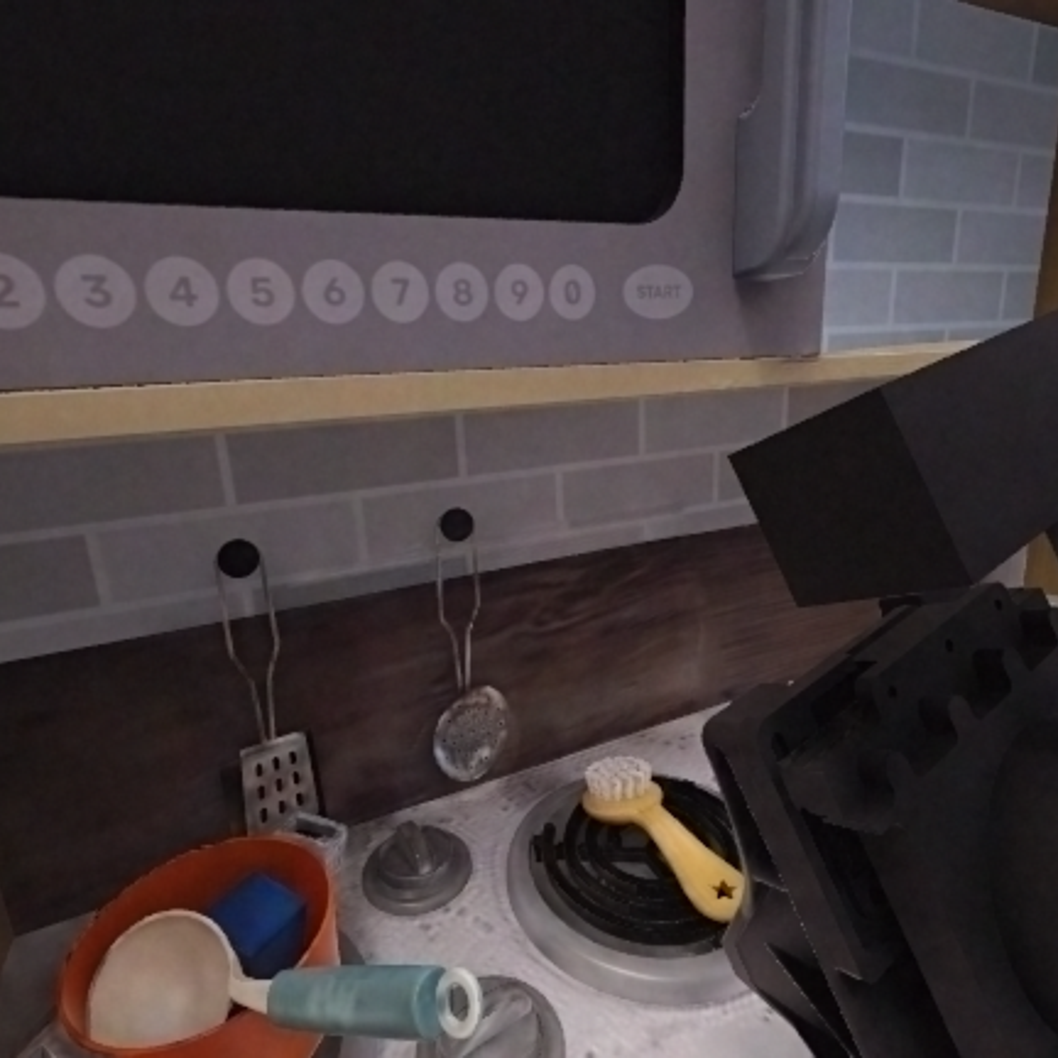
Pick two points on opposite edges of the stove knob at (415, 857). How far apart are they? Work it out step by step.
Real size ≈ 3.8 cm
Opposite edges: (380, 849), (451, 866)
Size in the image = √((451 − 380)² + (866 − 849)²) = 73 px
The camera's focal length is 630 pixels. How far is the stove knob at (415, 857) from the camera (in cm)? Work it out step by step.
Depth = focal length × real size / size in the image = 630 × 3.8 / 73 = 32.8 cm
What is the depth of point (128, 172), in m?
0.13
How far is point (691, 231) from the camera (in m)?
0.18
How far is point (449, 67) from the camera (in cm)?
15.5
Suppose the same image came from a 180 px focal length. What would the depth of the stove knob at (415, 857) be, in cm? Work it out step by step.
Depth = focal length × real size / size in the image = 180 × 3.8 / 73 = 9.4 cm
